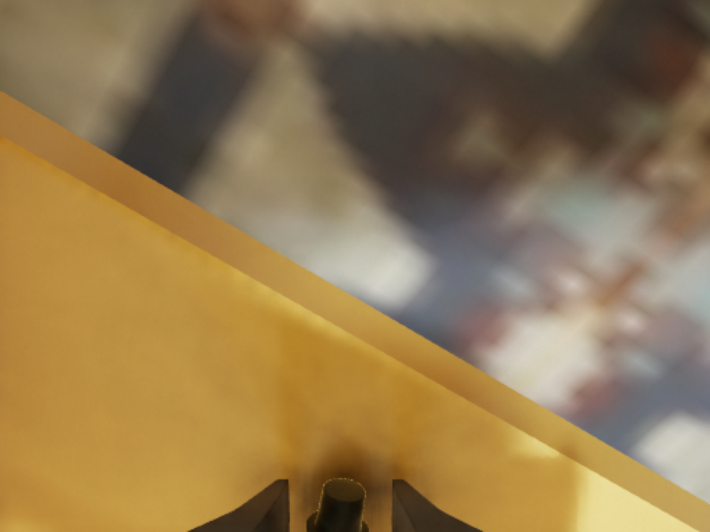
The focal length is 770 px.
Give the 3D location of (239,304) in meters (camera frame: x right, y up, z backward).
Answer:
(-0.025, -0.008, -0.165)

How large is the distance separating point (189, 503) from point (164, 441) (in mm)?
22

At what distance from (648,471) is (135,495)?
13.5cm

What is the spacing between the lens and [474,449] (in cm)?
18.3

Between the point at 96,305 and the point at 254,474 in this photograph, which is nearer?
the point at 96,305

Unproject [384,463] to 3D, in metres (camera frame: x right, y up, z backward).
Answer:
(0.007, -0.048, -0.187)

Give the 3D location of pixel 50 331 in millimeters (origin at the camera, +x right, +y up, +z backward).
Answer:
(-68, -15, -170)

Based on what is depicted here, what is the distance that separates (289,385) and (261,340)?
0.046 ft

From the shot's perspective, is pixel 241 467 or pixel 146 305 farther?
pixel 241 467

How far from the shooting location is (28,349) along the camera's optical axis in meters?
0.173

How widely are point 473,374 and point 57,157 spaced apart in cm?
10.7

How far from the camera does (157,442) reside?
0.610 ft

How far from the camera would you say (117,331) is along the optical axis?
170 mm

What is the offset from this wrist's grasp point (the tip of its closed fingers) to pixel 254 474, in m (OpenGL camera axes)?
(-0.021, 0.007, -0.001)

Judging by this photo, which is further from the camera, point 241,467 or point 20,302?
point 241,467

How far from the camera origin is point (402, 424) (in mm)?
180

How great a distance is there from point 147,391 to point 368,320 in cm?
5.4

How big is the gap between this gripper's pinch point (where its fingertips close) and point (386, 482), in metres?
0.012

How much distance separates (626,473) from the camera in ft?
0.644

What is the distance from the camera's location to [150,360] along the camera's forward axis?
17.3cm

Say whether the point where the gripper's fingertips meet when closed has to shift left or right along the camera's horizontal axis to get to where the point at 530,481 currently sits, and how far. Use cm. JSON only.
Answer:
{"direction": "right", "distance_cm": 4.7}

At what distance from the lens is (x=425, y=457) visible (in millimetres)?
185

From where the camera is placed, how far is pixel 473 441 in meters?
0.182

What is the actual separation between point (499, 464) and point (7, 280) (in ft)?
0.395
